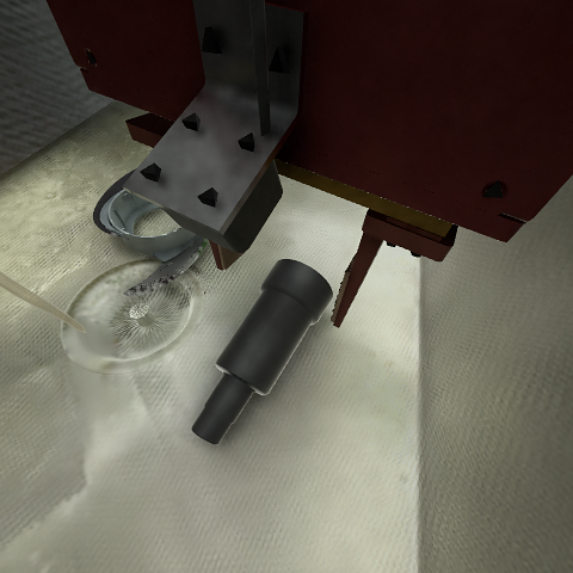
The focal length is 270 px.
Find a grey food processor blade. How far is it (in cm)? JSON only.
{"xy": [118, 205], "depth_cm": 21.1}
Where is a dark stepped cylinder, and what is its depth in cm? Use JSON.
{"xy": [296, 305], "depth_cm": 16.6}
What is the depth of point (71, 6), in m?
0.074
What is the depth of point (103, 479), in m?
0.140
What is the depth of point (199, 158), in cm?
6.1
